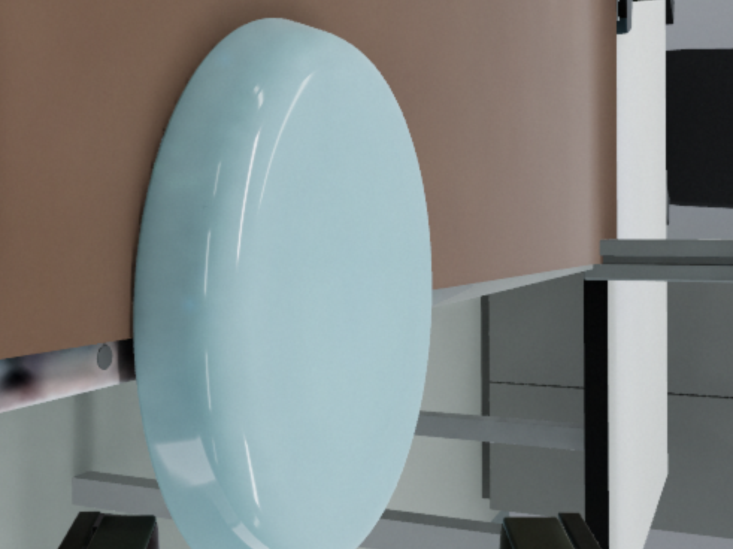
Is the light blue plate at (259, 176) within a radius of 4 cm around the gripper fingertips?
no

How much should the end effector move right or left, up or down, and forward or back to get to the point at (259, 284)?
In the tool frame, the point at (259, 284) is offset from the fingertips by 1.8 cm to the left, 4.3 cm up and 5.1 cm forward.

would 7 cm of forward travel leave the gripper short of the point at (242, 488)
no

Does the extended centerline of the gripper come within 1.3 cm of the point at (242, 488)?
no

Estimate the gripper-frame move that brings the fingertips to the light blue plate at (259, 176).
Using the gripper's own axes, the move from the fingertips to the light blue plate at (259, 176) is 1.8 cm to the left, 7.1 cm up and 5.6 cm forward.

